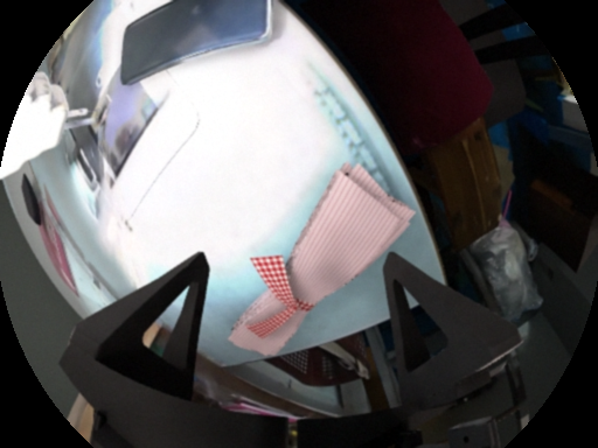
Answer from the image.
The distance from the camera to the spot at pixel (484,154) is 38.8 cm.
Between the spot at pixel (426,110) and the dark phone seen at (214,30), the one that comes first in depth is the dark phone seen at (214,30).
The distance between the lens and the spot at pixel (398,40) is 28.4 cm.
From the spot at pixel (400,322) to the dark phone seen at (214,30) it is 23.2 cm.
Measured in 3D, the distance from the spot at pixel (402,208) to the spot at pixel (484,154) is 51.5 cm.
